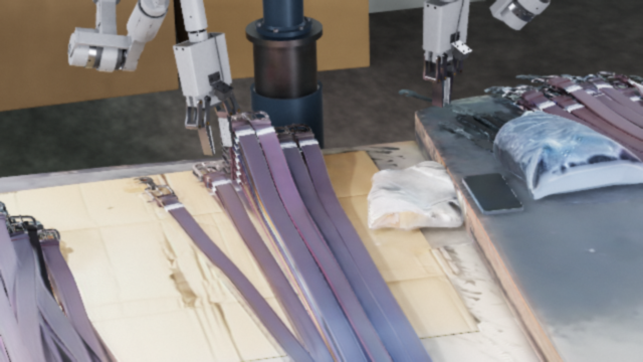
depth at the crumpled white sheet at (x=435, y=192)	3.95 m
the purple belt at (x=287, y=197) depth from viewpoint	3.93 m
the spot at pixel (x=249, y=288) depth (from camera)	3.69 m
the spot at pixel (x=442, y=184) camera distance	3.97 m
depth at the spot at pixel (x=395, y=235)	3.88 m
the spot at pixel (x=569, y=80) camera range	4.25 m
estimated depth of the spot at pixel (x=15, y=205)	4.05 m
